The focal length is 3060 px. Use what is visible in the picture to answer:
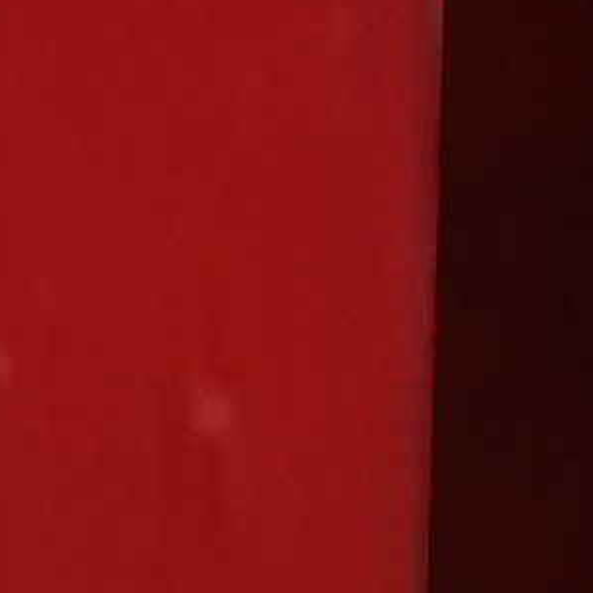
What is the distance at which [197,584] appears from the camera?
14.35 inches

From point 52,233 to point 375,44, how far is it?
51 millimetres

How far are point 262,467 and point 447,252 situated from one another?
1.39 inches

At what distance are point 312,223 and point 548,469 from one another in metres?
0.05

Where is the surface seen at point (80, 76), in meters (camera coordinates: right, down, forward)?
(-0.026, -0.026, 0.361)

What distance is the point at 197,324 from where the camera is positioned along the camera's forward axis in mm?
358

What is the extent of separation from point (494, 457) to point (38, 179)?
0.06 metres

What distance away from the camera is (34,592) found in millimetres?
377

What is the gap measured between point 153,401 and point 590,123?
63mm

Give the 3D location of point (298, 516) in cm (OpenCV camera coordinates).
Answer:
(0.0, 2.6, 35.6)

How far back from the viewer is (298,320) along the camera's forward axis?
0.35 metres

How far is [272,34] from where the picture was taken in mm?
347

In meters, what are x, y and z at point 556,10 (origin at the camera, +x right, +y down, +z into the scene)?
(0.030, -0.033, 0.360)

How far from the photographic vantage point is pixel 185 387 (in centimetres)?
36.1

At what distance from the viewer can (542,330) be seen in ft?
1.20

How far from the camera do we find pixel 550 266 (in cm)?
36.6

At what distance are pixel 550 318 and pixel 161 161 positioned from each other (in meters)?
0.05

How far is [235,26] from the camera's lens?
349 millimetres
